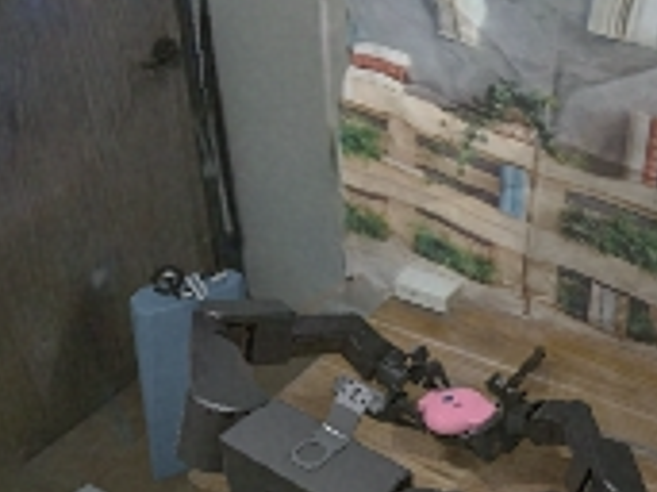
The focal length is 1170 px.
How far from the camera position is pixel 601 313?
7.868 feet

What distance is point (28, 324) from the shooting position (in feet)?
11.882

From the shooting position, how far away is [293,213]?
3949 mm

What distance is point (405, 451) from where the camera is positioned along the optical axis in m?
2.239

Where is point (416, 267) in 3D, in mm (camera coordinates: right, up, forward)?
(206, -48, 2698)

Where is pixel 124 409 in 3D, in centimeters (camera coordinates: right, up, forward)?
(-61.1, -50.4, 381.6)

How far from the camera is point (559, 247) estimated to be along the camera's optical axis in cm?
238.5

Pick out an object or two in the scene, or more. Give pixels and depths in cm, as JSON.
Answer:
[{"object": "pink mini sandwich press", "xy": [474, 409], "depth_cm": 214.0}]

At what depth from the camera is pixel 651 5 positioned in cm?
198.4

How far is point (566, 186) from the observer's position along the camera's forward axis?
7.507ft

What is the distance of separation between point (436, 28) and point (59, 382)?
198.2cm

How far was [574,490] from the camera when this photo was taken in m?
1.819

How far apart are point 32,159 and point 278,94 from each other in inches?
29.63
